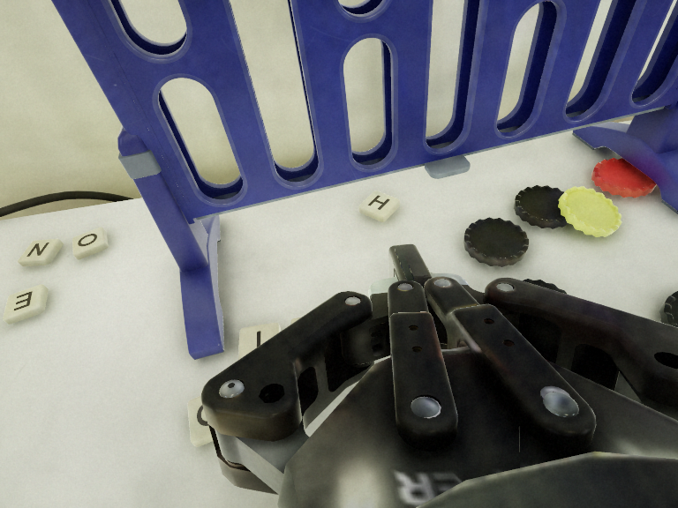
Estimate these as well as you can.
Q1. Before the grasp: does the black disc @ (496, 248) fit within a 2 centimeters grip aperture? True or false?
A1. false

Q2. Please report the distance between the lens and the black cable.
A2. 28.9 centimeters

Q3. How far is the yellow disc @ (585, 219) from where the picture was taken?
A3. 20.5 centimeters

